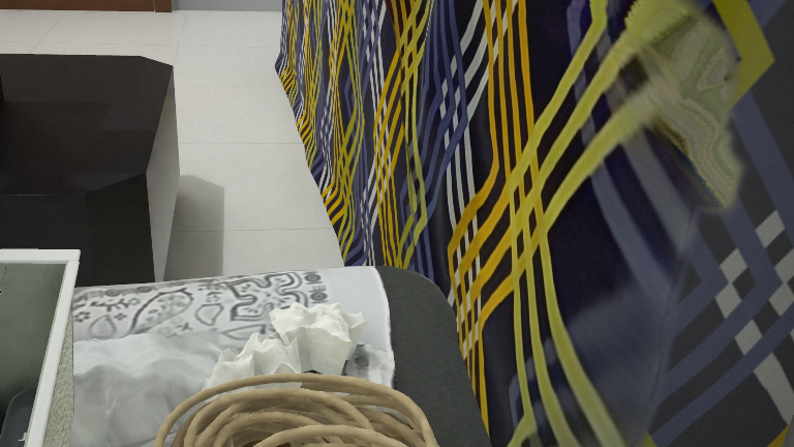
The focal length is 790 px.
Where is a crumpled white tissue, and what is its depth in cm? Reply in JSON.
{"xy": [328, 339], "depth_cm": 38.3}
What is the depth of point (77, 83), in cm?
127.4
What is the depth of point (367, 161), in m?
1.181
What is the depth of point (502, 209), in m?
0.660
